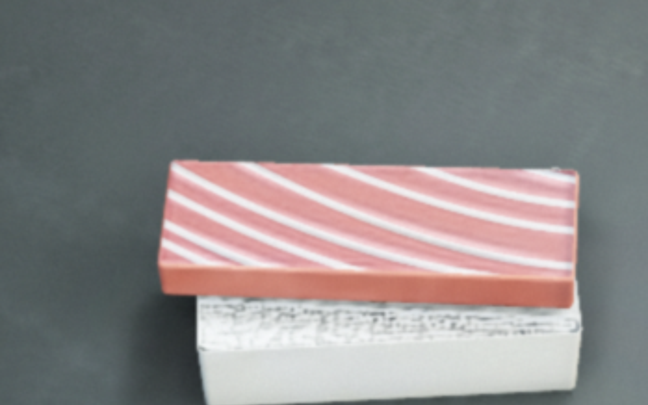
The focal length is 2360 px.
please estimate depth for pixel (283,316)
0.437 metres
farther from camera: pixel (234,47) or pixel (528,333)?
pixel (234,47)
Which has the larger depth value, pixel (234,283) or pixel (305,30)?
pixel (305,30)
